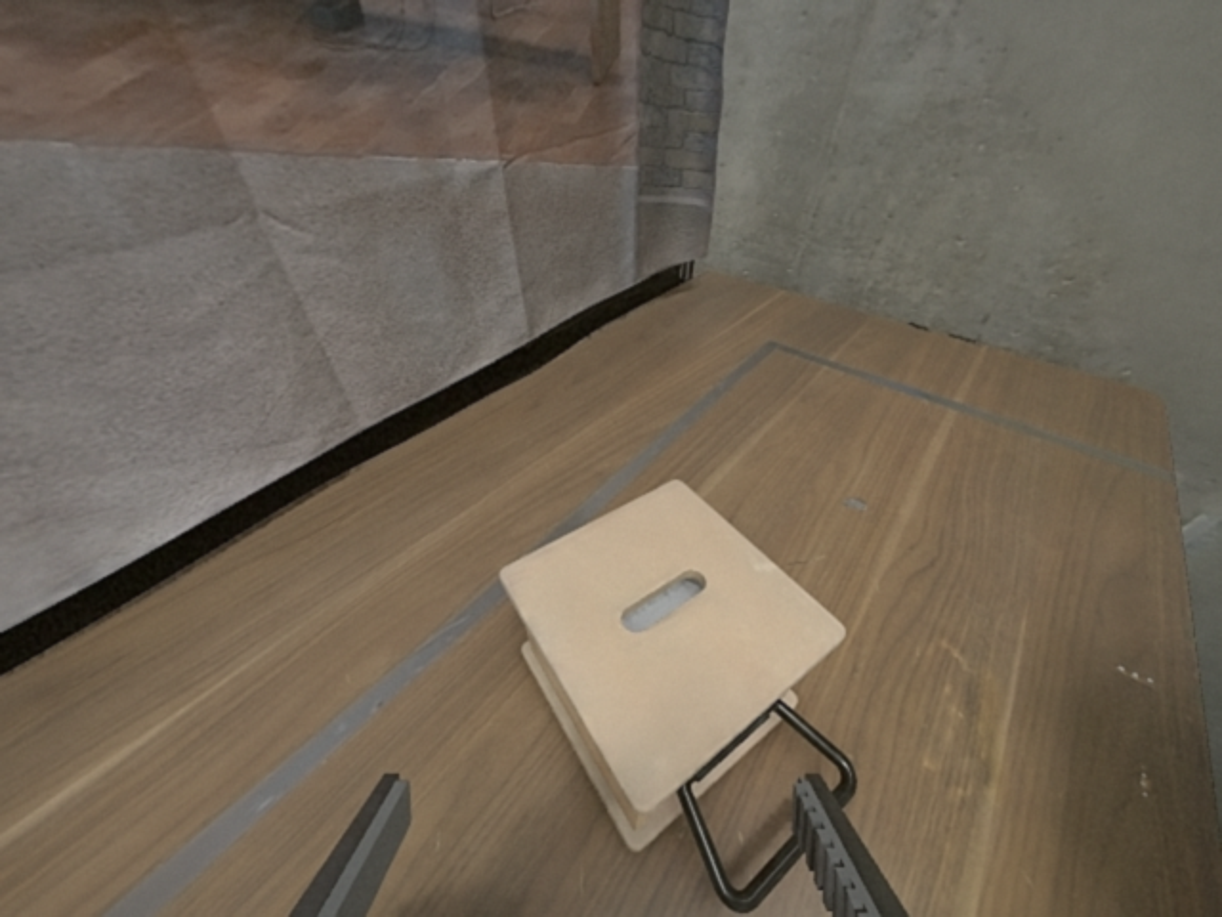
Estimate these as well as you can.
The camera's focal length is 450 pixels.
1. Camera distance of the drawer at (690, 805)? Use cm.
About 23.9 cm from the camera.
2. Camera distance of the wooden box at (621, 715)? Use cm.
About 22.3 cm from the camera.
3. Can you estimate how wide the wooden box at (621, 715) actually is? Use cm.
18.1 cm wide.
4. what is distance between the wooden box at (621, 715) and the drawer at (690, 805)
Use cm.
Straight line: 6.9 cm.
